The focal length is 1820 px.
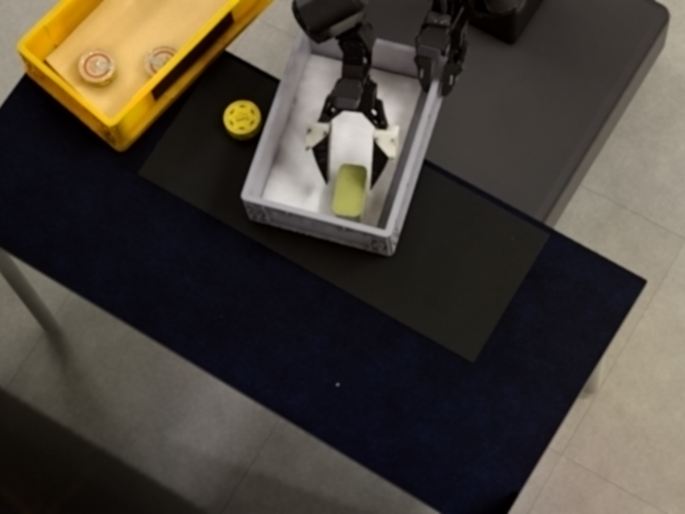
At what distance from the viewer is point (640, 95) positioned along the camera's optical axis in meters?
4.420

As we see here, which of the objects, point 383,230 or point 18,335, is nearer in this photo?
point 383,230

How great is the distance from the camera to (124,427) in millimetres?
4236

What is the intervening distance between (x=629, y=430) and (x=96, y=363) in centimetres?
125.0

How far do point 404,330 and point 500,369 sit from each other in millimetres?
198

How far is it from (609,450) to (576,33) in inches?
37.70

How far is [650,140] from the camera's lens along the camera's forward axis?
4379 millimetres

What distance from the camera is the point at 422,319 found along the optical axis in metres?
3.469

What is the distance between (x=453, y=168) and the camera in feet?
13.468

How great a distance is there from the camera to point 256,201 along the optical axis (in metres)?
3.457

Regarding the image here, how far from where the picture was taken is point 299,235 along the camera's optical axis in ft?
11.636

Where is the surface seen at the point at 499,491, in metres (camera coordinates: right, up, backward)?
(0.287, -0.430, -3.347)

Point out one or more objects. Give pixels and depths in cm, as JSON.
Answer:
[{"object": "yellow rectangular box", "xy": [147, 99], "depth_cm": 360.0}, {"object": "grey rectangular box", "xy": [416, 143], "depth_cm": 347.3}, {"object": "round yellow can", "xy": [238, 124], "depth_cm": 360.5}, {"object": "green rectangular tin", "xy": [352, 177], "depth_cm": 352.1}]

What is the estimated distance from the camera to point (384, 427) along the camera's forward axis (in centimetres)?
340.4

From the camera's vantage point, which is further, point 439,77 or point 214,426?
point 214,426

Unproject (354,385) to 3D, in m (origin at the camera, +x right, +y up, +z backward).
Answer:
(0.023, -0.242, -3.437)

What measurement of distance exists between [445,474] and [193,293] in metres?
0.602
